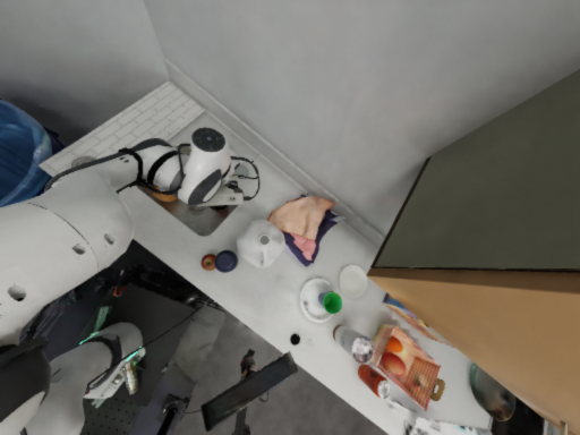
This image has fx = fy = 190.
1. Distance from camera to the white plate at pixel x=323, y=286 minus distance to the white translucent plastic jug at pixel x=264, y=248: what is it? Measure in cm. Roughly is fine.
By about 25 cm.
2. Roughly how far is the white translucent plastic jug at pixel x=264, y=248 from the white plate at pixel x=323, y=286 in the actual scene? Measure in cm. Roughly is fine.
Around 39 cm, point to point.
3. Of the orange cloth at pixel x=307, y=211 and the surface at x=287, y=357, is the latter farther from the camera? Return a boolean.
false
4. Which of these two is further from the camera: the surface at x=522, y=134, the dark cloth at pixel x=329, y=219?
It would be the dark cloth at pixel x=329, y=219.
